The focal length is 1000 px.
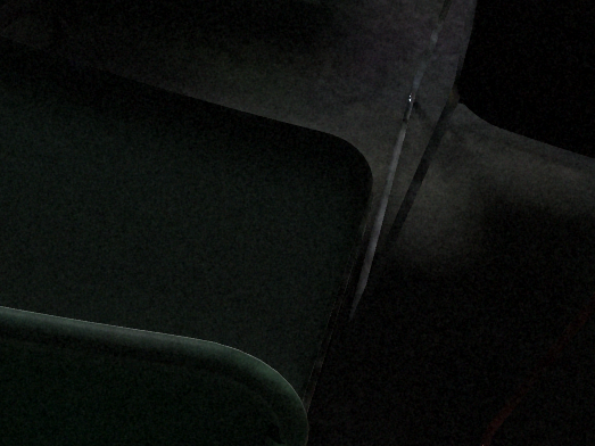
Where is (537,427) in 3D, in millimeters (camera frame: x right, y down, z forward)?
(311, 265, 1313)

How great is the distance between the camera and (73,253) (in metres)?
0.783

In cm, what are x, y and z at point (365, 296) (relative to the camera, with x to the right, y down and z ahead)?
(8.7, 9.4, 128.7)

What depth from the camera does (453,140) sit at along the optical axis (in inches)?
66.54

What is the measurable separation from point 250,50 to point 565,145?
832 millimetres

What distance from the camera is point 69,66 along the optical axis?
93.2 centimetres

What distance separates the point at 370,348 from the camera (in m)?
1.351

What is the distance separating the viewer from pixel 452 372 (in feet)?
4.425

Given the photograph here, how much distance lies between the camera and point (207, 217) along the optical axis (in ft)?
2.687

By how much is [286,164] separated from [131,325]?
212 mm

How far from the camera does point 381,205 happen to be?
1533 mm

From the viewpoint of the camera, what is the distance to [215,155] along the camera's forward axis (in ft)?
2.850

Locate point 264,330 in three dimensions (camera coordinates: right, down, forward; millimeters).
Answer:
(-25, 81, 750)

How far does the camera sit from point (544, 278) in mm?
1504
